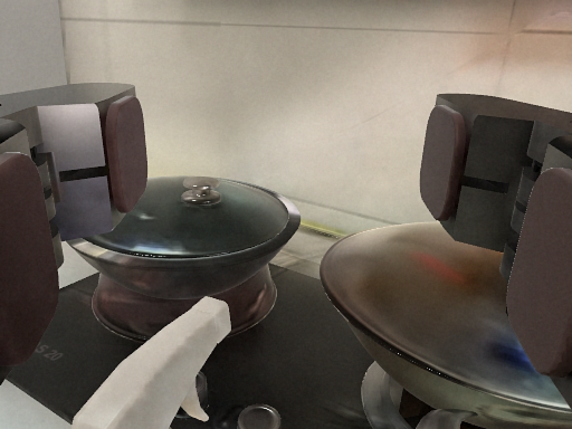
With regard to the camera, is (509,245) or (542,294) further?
(509,245)

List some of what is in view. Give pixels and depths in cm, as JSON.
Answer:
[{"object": "dark pot", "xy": [184, 286], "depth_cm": 50.3}]

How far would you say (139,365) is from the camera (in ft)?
0.60

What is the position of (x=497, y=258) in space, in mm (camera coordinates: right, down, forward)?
(186, 39, 391)

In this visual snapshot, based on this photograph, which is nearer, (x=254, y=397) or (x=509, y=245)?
(x=509, y=245)

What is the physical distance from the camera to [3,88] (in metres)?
0.95

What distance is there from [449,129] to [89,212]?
94mm

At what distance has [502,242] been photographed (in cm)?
11.1

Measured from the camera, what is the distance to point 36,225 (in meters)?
0.07

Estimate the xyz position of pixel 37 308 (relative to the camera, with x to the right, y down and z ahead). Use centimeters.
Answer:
(-4.0, 1.5, 7.1)

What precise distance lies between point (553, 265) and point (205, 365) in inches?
20.00

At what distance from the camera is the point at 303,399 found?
484mm

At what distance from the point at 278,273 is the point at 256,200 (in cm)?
18.8

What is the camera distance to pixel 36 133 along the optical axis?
0.295 ft

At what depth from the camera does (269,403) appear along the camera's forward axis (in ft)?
1.56

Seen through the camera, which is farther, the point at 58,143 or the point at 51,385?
the point at 51,385

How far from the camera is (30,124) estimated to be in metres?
0.09

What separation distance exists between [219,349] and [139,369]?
0.39 metres
